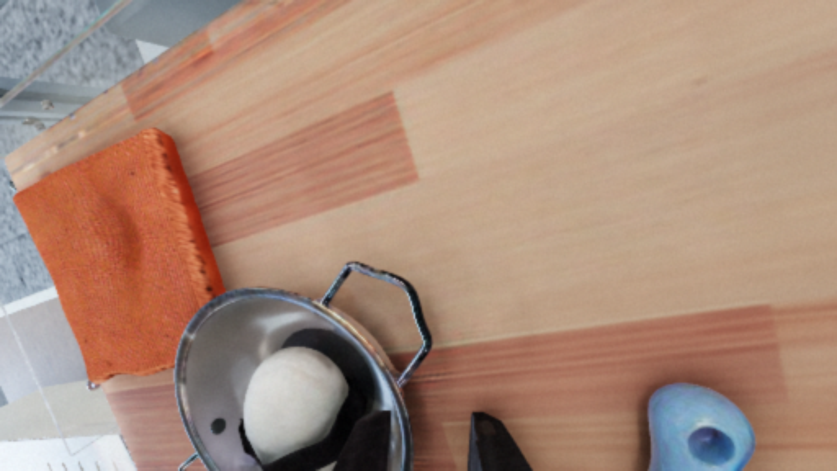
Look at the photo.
[INFO] Cam-frame TCP up/down to face the orange cloth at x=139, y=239: Up
[INFO] the spot at x=254, y=130 separation from fingertips: 131 mm
[INFO] sideways offset of the orange cloth from fingertips: Left by 131 mm
[INFO] forward end effector travel left to the orange cloth: 59 mm
